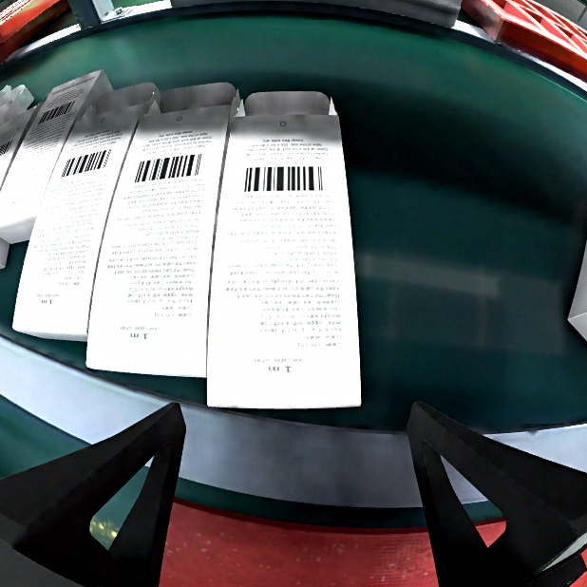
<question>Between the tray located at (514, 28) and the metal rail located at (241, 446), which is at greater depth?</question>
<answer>The tray.</answer>
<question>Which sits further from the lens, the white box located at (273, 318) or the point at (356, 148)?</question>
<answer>The point at (356, 148).</answer>
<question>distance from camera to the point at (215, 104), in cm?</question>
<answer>18.7 cm.</answer>
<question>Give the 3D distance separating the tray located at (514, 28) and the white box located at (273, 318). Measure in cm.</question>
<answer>41.2 cm.</answer>
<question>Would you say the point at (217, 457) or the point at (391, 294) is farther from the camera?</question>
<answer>The point at (391, 294).</answer>
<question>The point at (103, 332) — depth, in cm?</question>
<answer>12.6 cm.</answer>
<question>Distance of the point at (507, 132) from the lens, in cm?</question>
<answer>19.7 cm.</answer>
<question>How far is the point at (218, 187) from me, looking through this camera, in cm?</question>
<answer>14.6 cm.</answer>
